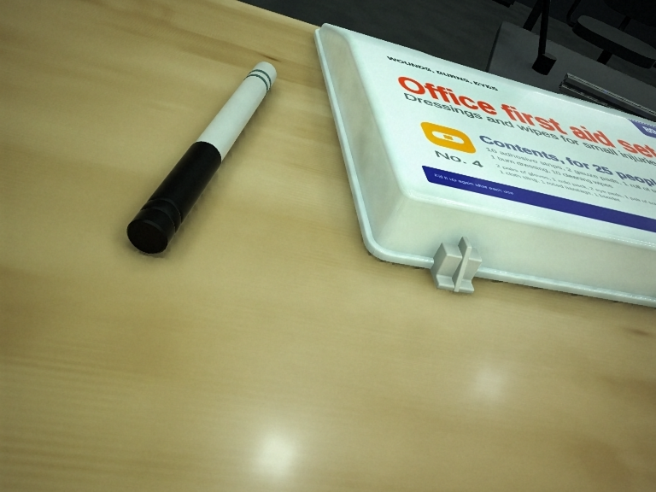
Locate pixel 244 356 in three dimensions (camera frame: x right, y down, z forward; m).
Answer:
(-0.022, 0.029, 0.146)

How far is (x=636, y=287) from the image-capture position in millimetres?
224

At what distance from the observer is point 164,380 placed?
0.133 meters

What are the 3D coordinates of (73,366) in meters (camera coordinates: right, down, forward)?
(-0.058, 0.027, 0.128)

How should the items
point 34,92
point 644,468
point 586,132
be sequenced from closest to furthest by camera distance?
point 644,468
point 34,92
point 586,132

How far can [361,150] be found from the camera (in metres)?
0.226

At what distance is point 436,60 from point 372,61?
55 millimetres

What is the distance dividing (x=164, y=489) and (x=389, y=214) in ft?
0.359

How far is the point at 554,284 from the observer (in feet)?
0.700

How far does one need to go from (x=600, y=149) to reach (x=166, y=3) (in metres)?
0.238

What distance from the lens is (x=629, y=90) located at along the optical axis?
1.132 m

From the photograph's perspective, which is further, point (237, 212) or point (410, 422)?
point (237, 212)

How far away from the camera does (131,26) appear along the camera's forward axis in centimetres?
27.1

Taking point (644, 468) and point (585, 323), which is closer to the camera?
point (644, 468)

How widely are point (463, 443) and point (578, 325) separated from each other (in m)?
0.083

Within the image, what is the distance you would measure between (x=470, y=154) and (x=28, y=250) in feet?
0.510

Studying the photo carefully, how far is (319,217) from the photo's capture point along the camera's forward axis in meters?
0.203

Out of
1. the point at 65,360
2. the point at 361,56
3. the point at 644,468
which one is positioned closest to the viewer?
the point at 65,360

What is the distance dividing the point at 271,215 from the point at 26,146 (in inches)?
3.19

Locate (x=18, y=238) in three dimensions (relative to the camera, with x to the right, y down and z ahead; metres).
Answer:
(-0.083, -0.002, 0.151)

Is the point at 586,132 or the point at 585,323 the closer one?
the point at 585,323

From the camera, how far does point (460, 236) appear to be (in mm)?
194

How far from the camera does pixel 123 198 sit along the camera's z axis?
176 mm
